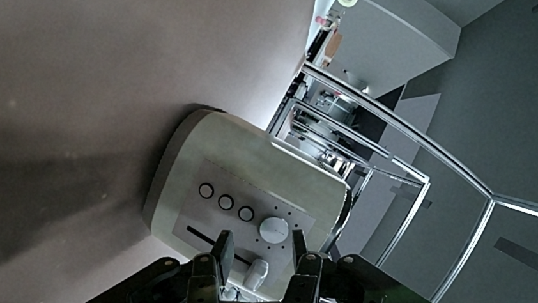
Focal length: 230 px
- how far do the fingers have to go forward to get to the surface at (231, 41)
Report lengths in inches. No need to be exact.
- ~3 inches
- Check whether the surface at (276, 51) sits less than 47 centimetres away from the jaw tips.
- Yes
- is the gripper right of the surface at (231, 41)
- Yes
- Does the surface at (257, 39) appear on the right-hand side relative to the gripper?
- No
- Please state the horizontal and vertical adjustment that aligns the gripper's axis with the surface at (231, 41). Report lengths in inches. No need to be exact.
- 1 inch left, 7 inches up
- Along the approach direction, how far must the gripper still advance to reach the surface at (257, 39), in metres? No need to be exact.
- ~0.15 metres
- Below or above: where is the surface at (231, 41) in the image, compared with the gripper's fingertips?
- Above
